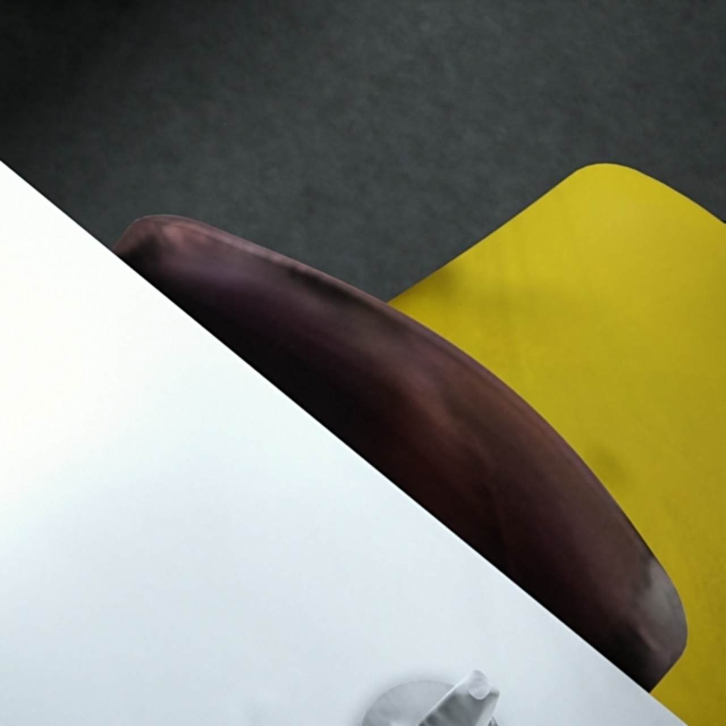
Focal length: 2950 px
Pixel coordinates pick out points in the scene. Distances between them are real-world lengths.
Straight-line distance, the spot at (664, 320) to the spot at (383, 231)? ~0.63 m
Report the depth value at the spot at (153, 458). ~1.89 m
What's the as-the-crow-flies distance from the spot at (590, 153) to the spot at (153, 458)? ~1.27 m
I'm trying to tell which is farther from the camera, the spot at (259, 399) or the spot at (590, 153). the spot at (590, 153)
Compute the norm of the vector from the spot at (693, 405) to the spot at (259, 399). ~0.53 m
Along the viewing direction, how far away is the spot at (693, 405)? ~2.34 m
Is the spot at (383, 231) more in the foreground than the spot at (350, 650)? nope
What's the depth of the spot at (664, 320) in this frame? ~2.36 m
